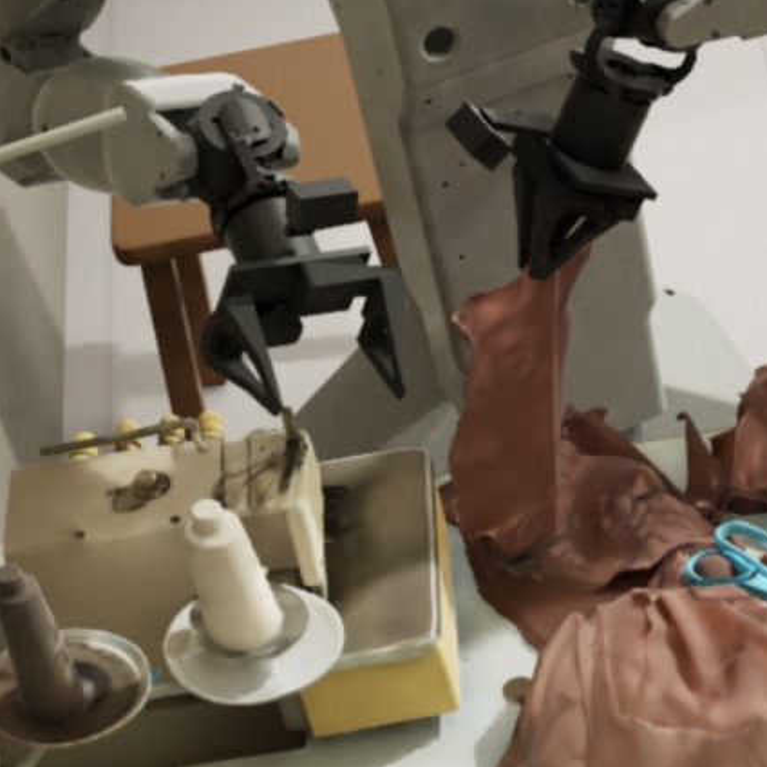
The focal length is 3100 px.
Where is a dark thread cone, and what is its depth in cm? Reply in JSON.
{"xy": [49, 655], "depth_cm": 197.5}
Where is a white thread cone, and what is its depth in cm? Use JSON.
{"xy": [232, 624], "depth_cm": 199.2}
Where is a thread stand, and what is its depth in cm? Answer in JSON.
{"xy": [219, 675], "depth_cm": 203.3}
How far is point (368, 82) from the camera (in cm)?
250.1
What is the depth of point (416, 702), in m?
2.21
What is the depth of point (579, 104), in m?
2.12
